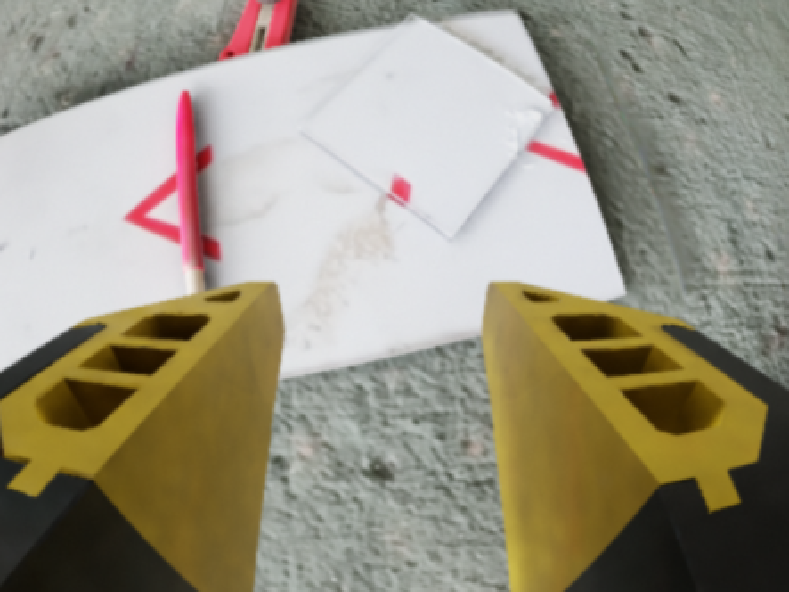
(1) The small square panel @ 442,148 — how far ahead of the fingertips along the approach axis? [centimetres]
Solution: 14.0cm forward.
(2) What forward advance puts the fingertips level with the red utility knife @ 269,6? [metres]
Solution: Estimated 0.231m.
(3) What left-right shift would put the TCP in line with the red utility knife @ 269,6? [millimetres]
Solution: About 72mm left, I think.
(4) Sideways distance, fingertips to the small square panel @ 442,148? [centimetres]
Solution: Estimate: 2.6cm right.
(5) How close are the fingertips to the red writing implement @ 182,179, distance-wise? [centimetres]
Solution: It's 15.9cm.
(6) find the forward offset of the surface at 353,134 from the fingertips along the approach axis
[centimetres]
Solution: Estimated 14.5cm.
